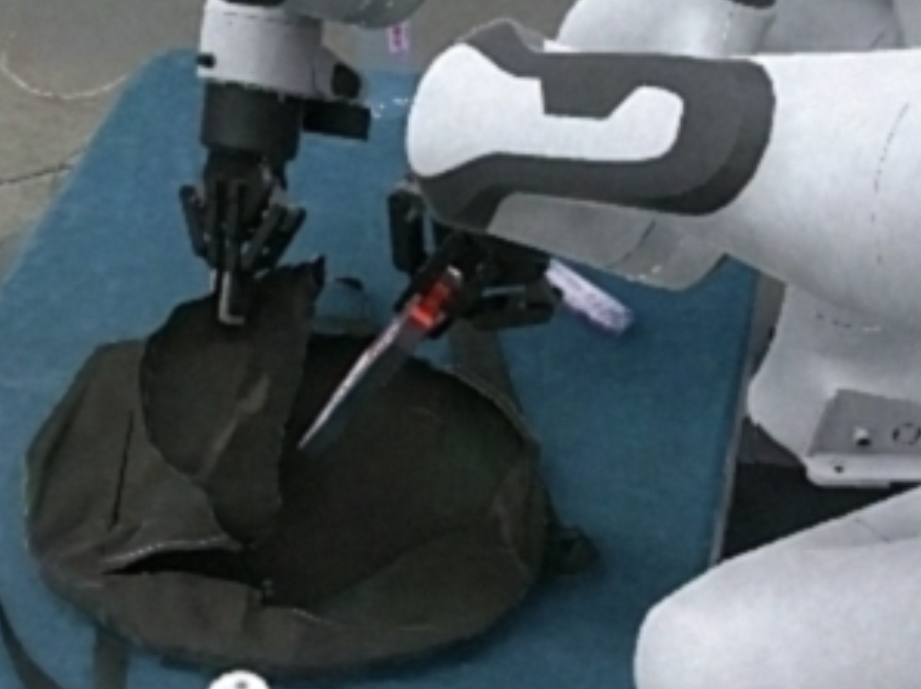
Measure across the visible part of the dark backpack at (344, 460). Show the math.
Physical span ≈ 44.1 cm
Edges: (58, 596), (512, 382)
Span in pixels = √((512 - 58)² + (596 - 382)²) = 502 px
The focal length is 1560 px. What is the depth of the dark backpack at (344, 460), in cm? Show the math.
Distance from the camera = focal length · physical span / span in pixels = 1560 · 44.1 / 502 = 137.0 cm
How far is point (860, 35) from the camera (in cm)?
107.5
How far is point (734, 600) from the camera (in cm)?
73.2
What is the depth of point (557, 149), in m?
0.66
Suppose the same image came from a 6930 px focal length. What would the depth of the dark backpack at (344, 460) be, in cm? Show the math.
Distance from the camera = focal length · physical span / span in pixels = 6930 · 44.1 / 502 = 608.8 cm
